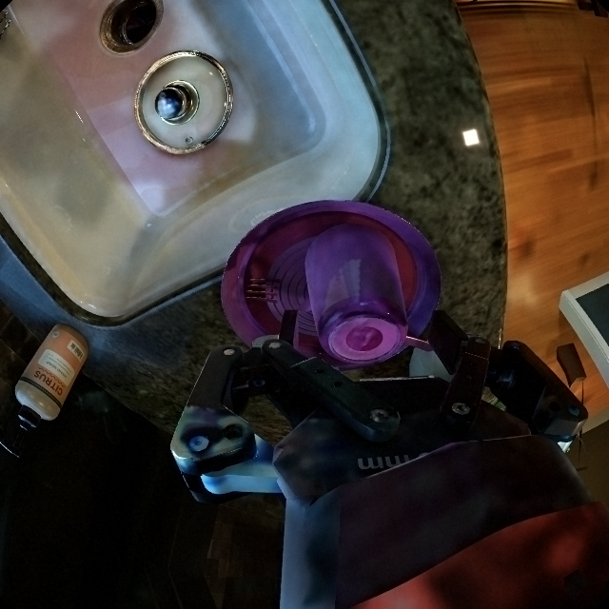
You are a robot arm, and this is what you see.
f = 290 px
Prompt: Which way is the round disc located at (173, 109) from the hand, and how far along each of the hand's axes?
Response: Left by 0.204 m; up by 0.193 m; forward by 0.192 m.

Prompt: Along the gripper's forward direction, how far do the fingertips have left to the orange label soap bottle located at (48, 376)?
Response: 0.026 m.

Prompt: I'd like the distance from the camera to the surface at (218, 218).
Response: 0.316 m.

